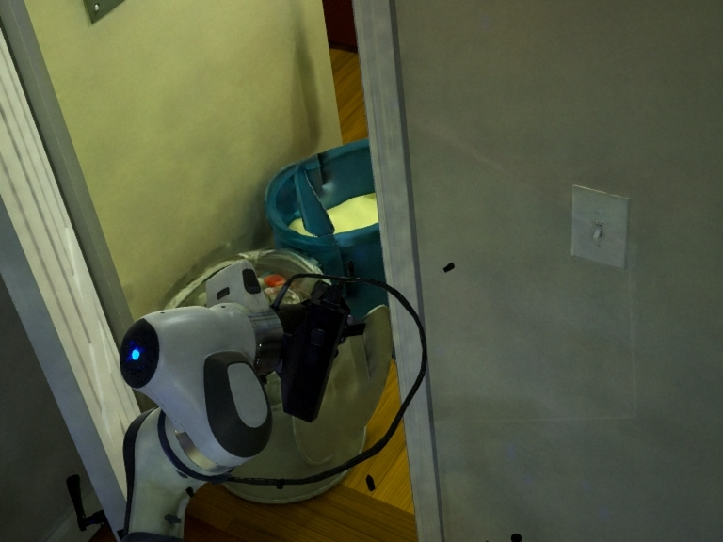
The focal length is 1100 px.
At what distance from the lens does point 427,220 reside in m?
1.68

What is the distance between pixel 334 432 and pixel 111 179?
84.1 cm

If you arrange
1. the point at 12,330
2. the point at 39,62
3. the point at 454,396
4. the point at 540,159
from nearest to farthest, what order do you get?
1. the point at 540,159
2. the point at 454,396
3. the point at 39,62
4. the point at 12,330

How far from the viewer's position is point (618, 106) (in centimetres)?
137.2

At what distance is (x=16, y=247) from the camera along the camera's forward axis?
1.32 meters

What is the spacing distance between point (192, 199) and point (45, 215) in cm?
108.3

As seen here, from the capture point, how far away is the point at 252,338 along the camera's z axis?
119.1cm

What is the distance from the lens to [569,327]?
1670 millimetres

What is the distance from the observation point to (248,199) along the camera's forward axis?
305.2 centimetres

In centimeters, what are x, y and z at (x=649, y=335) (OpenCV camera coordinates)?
(41.6, 9.3, 159.3)

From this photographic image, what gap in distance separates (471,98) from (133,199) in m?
1.33

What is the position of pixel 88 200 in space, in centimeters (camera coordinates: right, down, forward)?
(-58.4, -15.0, 235.1)

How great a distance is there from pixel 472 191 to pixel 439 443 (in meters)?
0.63

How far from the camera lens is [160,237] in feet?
9.04

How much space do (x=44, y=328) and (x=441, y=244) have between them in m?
0.61

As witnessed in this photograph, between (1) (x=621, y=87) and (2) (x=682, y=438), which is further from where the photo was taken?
(2) (x=682, y=438)

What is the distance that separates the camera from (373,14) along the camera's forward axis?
57.82 inches

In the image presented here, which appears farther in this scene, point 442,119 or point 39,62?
point 39,62

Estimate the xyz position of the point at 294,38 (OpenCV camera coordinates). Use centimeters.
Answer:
(-18.5, -64.1, 303.1)

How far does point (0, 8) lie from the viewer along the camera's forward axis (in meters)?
1.99

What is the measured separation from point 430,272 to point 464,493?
0.56 metres

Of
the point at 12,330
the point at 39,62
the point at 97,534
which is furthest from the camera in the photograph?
the point at 97,534

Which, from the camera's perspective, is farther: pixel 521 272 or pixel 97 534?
pixel 97 534
